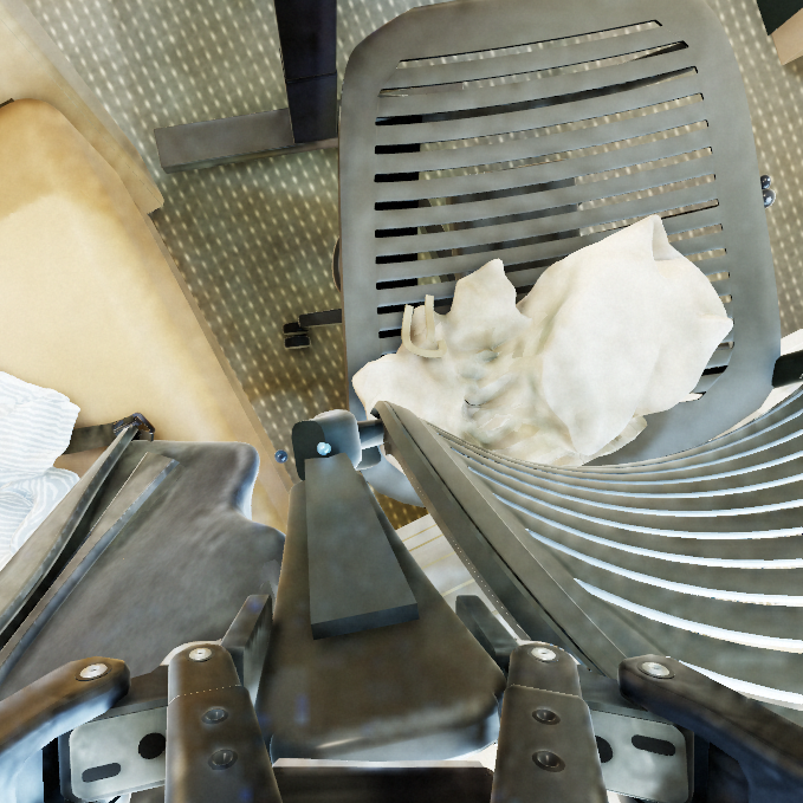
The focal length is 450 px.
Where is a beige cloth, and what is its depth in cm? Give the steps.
Pixel: (533, 384)
Edges: (491, 260), (595, 457)
Size in the image = sqrt((595 - 491)**2 + (457 - 260)**2) = 223 px
Actual size ~ 22.8 cm
Distance = focal length * actual size / size in the image = 450 * 22.8 / 223 = 46.0 cm
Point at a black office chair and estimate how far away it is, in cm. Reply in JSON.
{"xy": [421, 672], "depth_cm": 9.2}
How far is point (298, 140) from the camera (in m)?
0.793
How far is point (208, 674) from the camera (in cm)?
8.1
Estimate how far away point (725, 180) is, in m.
0.466
